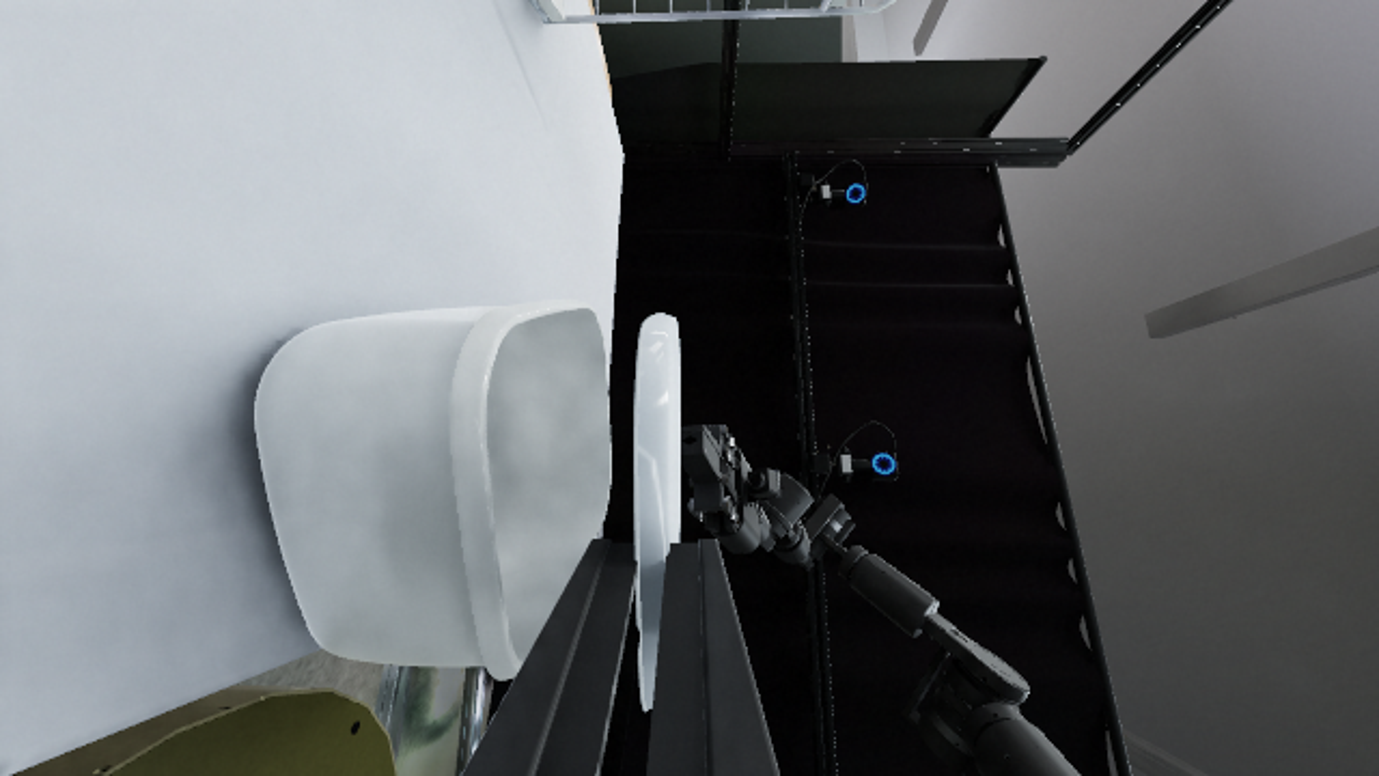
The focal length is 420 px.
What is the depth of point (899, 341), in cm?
122.0
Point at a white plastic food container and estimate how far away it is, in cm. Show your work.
Pixel: (408, 555)
Endpoints: (423, 310), (452, 665)
Size in the image = √((452 − 423)² + (665 − 310)²) = 356 px
True size ≈ 9.6 cm
Depth = focal length × true size ÷ size in the image = 420 × 9.6 ÷ 356 = 11.3 cm
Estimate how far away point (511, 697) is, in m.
0.062
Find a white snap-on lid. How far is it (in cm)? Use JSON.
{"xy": [653, 458], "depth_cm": 9.2}
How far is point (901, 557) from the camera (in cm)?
108.5
